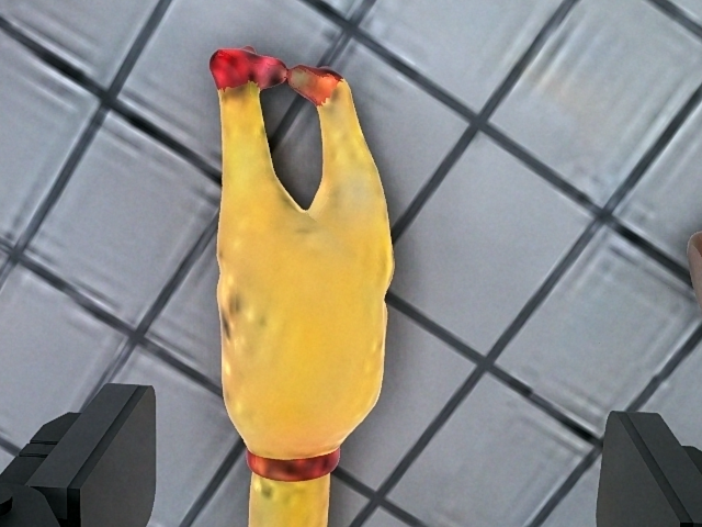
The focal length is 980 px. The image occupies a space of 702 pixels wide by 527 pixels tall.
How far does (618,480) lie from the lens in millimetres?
142

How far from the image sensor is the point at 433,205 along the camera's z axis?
0.241 metres

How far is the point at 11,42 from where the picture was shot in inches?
9.33

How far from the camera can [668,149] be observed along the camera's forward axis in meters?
0.235

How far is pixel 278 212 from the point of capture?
223 mm

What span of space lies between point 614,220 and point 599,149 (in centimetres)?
1.8

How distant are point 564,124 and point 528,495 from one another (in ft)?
0.322

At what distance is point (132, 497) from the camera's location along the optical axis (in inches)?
5.55

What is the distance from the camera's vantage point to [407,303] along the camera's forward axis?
0.248 metres

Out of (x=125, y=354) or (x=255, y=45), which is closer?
(x=255, y=45)

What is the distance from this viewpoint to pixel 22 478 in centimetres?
12.6

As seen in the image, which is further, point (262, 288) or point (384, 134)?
point (384, 134)

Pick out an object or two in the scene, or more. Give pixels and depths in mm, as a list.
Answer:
- yellow rubber chicken (315, 288): 212 mm

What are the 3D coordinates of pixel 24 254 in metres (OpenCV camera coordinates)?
(-0.083, -0.002, 0.251)

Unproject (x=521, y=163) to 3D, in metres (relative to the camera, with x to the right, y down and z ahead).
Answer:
(0.041, -0.024, 0.237)

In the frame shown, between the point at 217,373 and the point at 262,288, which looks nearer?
the point at 262,288

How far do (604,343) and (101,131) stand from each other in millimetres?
136

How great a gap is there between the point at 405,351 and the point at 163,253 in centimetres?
6.6
